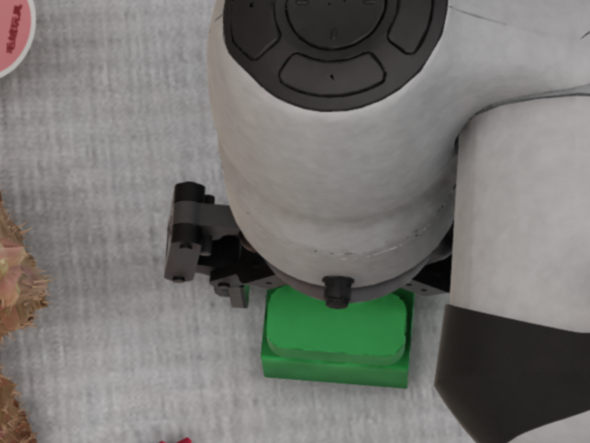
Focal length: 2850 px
Distance of the spot at pixel 291,21 from the lens? Report lengths in inches. Digits only.
=> 34.6
What depth does the camera see the spot at pixel 16,98 at? Report lengths in inches. Digits only.
=> 50.4
Can you tell if the spot at pixel 297,315 is more than 90 inches away from the camera? True or false?
=> false
What's the camera depth reading for the spot at pixel 157,105? Report lengths in inches. Digits only.
=> 50.3
Looking at this photo, what's the depth of the spot at pixel 270,111? Report lengths in inches. Digits only.
=> 34.8
